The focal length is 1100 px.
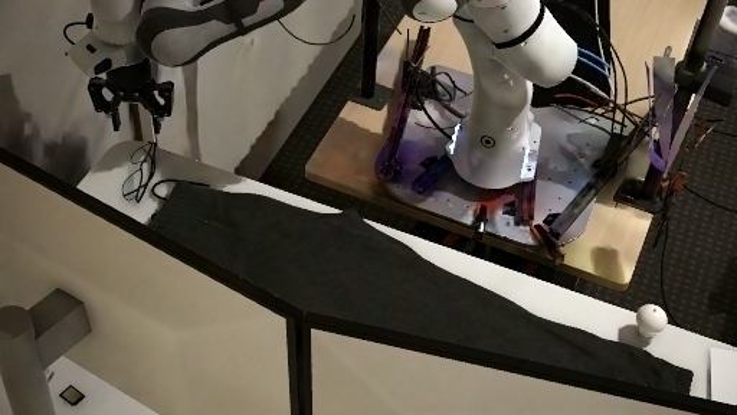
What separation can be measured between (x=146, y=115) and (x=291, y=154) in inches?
36.13

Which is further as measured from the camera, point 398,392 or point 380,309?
point 380,309

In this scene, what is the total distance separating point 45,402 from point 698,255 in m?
2.259

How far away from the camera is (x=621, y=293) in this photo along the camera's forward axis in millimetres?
3021

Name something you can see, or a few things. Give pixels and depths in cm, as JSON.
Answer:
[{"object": "small white round figurine", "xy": [655, 316], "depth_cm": 172.4}]

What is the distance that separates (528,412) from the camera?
3.532ft

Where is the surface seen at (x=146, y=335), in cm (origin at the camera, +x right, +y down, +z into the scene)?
(-24.8, 14.2, 122.4)

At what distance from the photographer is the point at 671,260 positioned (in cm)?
311.2

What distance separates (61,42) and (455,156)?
79.7cm

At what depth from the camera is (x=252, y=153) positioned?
3.123 meters

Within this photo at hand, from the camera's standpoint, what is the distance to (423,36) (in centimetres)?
249.2

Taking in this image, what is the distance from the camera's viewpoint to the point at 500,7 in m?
1.782

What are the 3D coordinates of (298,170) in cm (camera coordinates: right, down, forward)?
(-20.9, -11.0, 328.1)

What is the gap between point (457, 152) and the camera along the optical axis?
218.9 cm

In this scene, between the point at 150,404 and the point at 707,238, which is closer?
the point at 150,404

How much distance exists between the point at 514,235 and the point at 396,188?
0.844 ft

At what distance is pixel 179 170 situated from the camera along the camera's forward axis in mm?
1973

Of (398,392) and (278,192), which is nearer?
(398,392)
